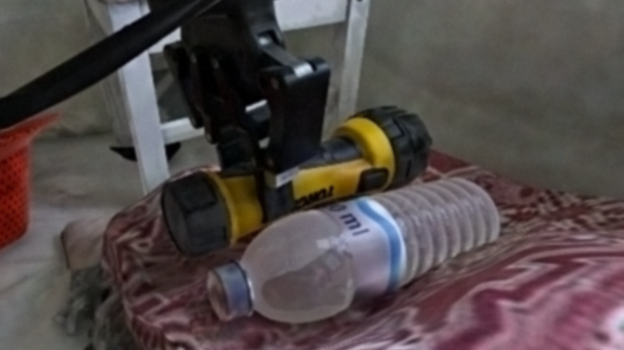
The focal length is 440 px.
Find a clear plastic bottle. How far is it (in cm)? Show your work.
Location: (338, 245)
Opposite edges: (355, 198), (387, 292)
Size in the image = sqrt((387 - 355)**2 + (292 - 198)**2) = 99 px
Actual size ~ 5.7 cm
Distance = focal length * actual size / size in the image = 440 * 5.7 / 99 = 25.3 cm
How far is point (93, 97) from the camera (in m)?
0.729
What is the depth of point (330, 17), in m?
0.491
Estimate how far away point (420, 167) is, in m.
0.337
